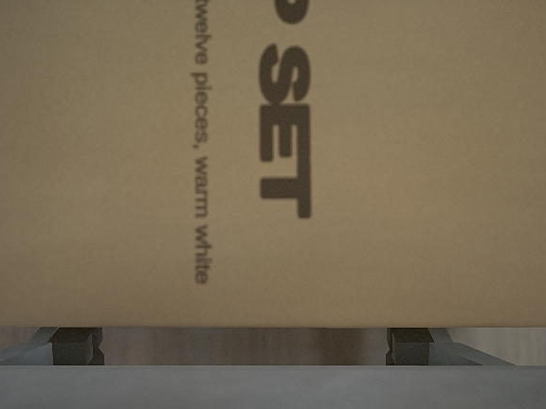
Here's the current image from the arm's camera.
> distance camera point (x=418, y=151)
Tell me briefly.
Looks like 177 millimeters.
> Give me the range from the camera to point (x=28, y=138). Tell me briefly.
Around 180 millimeters.
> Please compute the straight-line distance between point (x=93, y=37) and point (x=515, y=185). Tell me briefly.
Roughly 109 millimeters.
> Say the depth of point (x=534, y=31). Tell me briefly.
178 millimeters.
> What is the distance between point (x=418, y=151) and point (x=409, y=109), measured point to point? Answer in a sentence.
The distance is about 10 millimeters.
